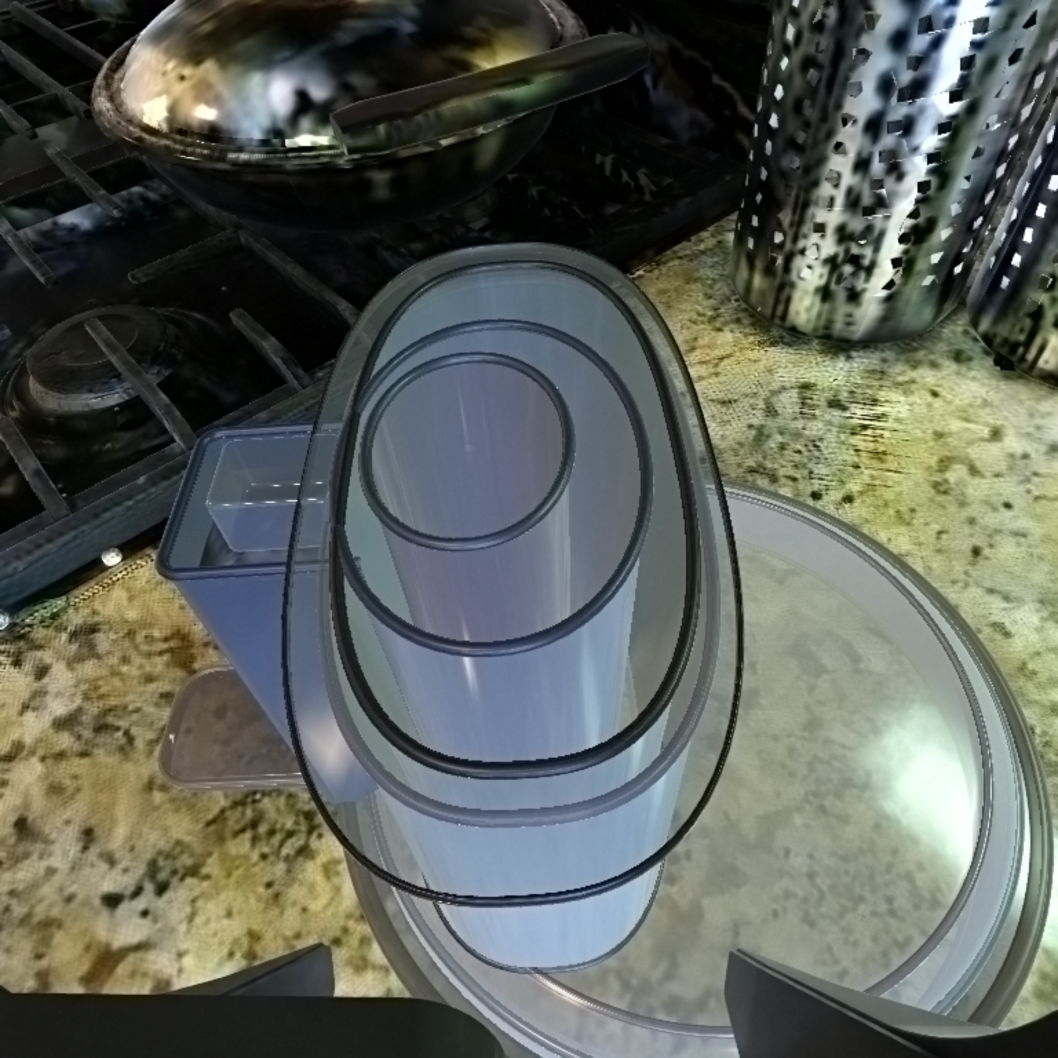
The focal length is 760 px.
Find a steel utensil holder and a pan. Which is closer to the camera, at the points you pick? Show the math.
Steel utensil holder: at (830, 278), depth ≈ 35.5 cm
Pan: at (429, 116), depth ≈ 28.7 cm
Depths: 28.7 < 35.5
Closer: pan
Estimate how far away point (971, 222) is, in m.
0.335
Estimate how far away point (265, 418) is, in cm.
34.4
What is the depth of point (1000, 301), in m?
0.356
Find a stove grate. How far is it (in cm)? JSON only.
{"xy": [154, 492], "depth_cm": 31.9}
